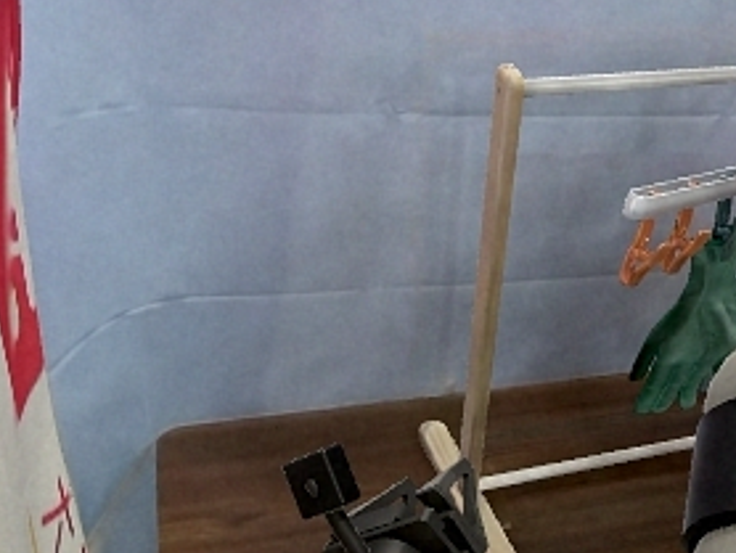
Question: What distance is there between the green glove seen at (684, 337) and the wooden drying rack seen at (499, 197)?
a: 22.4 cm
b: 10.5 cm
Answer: a

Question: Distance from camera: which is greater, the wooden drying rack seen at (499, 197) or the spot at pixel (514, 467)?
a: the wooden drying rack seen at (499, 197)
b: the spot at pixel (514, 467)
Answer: b

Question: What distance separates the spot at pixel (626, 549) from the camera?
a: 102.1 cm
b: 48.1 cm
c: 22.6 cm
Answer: a

